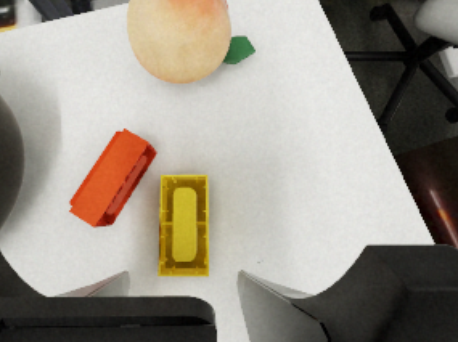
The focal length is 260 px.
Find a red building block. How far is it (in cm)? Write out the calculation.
Pixel: (124, 156)
Opposite edges: (85, 221), (140, 138)
Size in pixels = sqrt((140 - 85)^2 + (221 - 138)^2) = 100 px
Real size ≈ 6.2 cm
Distance = focal length * real size / size in pixels = 260 * 6.2 / 100 = 16.1 cm
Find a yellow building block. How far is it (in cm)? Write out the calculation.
Pixel: (188, 228)
Opposite edges: (183, 175), (183, 276)
Size in pixels = 276 - 175 = 101 px
Real size ≈ 6.6 cm
Distance = focal length * real size / size in pixels = 260 * 6.6 / 101 = 17.0 cm
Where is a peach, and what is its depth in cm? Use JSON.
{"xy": [175, 2], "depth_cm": 14.7}
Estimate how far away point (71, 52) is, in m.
0.23
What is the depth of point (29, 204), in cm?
19.9
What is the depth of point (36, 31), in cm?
23.2
